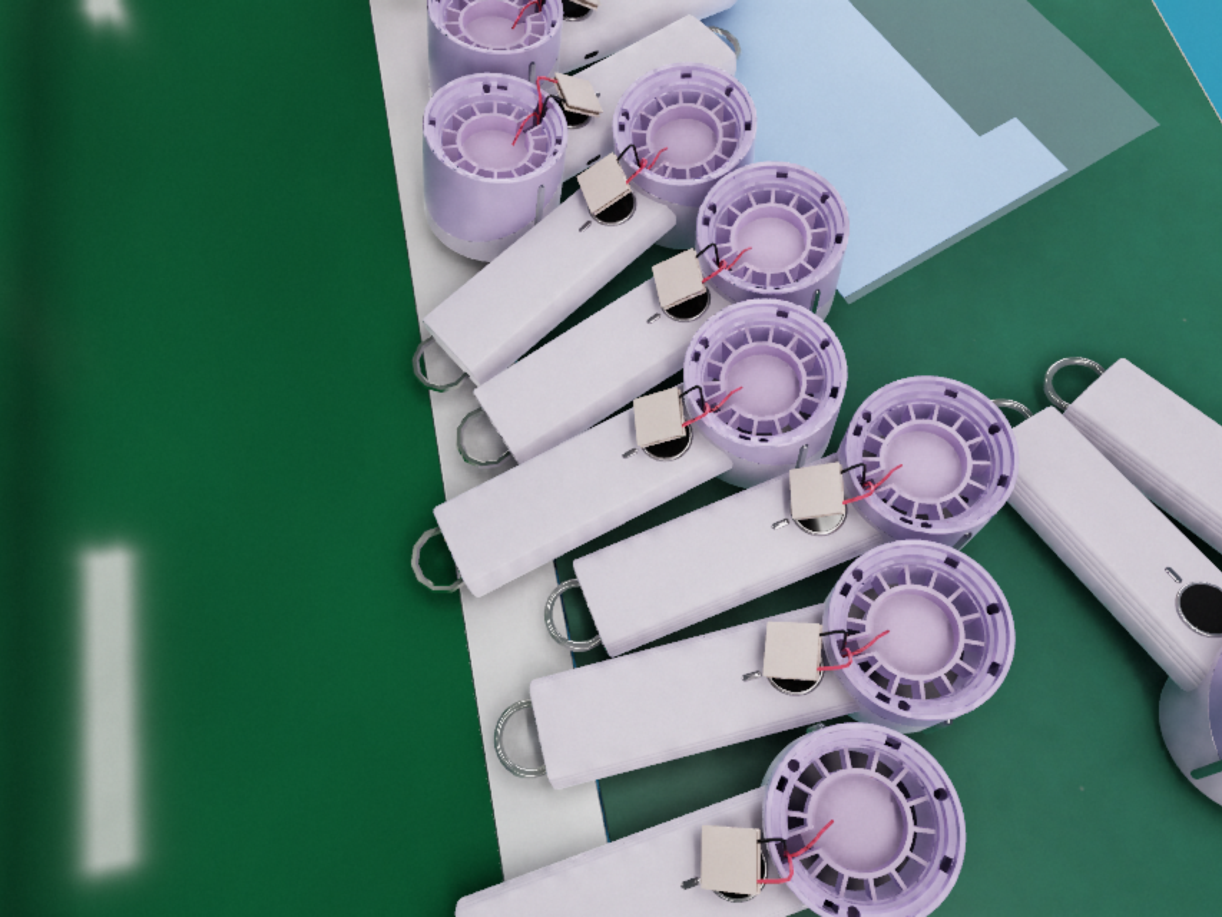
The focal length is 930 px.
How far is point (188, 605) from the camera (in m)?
0.393
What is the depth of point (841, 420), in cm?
42.5
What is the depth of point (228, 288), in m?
0.450
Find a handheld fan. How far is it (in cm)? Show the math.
Location: (830, 506)
Edge pixels: (604, 646), (1006, 419)
Size in the image = √((1006 - 604)² + (646 - 419)²) = 462 px
True size ≈ 18.0 cm
Distance = focal length · true size / size in the image = 930 · 18.0 / 462 = 36.2 cm
